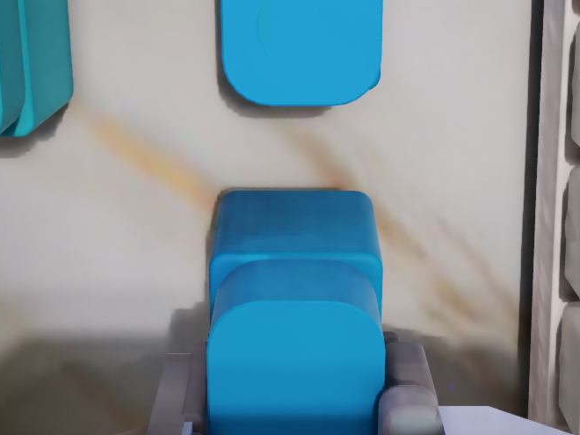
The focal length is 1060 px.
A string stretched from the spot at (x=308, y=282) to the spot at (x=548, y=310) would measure 3.4 in.
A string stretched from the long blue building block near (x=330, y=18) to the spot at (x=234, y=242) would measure 1.7 in.
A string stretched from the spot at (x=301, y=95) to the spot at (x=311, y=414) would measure 2.3 in.
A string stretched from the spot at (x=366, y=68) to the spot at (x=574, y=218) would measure 2.6 in.
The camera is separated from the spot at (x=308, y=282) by 6.9 in.
